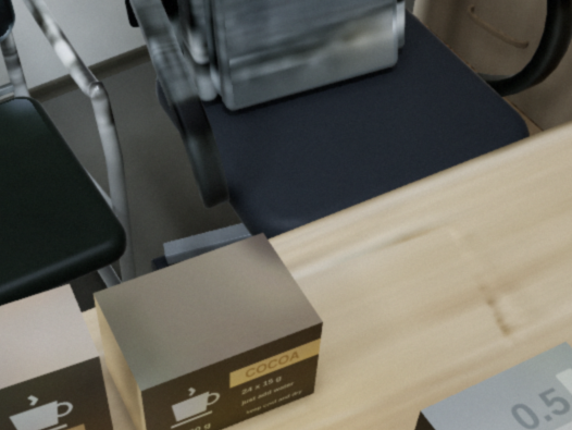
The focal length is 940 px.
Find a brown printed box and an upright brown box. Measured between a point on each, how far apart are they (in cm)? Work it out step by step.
Brown printed box: at (245, 343), depth ≈ 70.4 cm
Upright brown box: at (34, 405), depth ≈ 65.6 cm
Offset in the image plane ≈ 15.7 cm
Depth offset = 70.4 − 65.6 = 4.8 cm
Straight-line distance = √(offset in the image plane² + depth offset²) = √(15.7² + 4.8²) = 16.4 cm
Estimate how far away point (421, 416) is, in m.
0.69
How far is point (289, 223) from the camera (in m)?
1.37
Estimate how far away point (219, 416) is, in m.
0.76
